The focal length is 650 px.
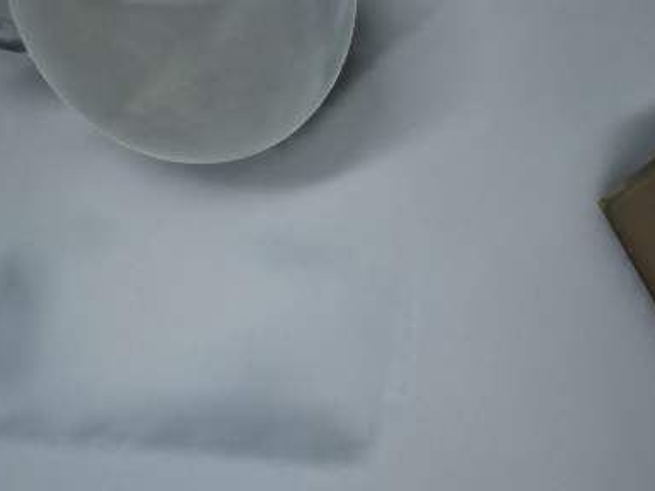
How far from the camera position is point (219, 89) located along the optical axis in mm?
200

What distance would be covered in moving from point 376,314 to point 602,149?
127 millimetres

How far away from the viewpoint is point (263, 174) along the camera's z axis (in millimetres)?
267

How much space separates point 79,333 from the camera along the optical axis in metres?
0.244

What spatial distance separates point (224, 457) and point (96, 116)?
125 mm

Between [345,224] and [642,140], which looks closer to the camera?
[345,224]

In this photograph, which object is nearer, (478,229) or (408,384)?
(408,384)

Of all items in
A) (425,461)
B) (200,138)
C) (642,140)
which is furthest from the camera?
(642,140)

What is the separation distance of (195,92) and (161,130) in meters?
0.022

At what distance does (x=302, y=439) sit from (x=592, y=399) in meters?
0.113

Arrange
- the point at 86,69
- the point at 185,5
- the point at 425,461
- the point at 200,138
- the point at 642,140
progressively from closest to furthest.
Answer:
1. the point at 185,5
2. the point at 86,69
3. the point at 200,138
4. the point at 425,461
5. the point at 642,140

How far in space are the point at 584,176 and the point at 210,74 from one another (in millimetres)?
169

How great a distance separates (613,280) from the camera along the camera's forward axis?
265mm

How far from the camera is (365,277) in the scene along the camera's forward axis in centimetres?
25.8

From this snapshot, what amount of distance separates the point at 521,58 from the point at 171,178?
0.535 feet

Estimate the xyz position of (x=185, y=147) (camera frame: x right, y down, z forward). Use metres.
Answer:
(-0.048, -0.033, 0.223)

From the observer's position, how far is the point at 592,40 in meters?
0.299

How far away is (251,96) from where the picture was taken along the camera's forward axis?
207 mm

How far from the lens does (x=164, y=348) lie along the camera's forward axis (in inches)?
9.62

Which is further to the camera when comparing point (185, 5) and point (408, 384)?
point (408, 384)

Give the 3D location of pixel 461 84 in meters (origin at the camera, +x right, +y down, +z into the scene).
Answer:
(0.059, -0.071, 0.286)

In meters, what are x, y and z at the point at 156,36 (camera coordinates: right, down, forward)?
(-0.047, -0.057, 0.182)

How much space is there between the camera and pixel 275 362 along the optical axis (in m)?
0.246
